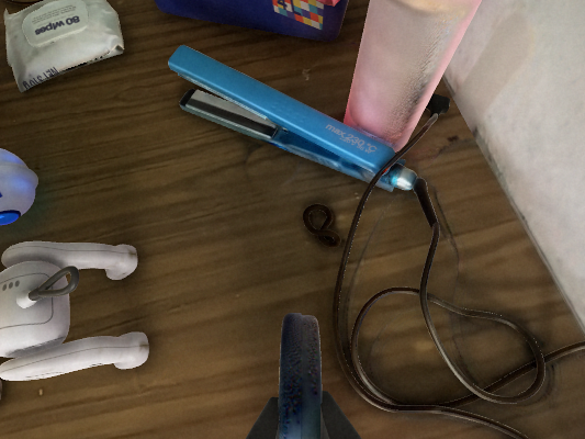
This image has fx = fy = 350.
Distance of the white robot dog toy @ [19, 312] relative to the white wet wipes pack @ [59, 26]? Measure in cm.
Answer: 34.9cm
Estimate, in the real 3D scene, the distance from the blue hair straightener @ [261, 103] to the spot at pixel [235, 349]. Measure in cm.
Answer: 22.8cm
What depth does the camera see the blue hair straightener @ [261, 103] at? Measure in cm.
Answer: 33.9cm
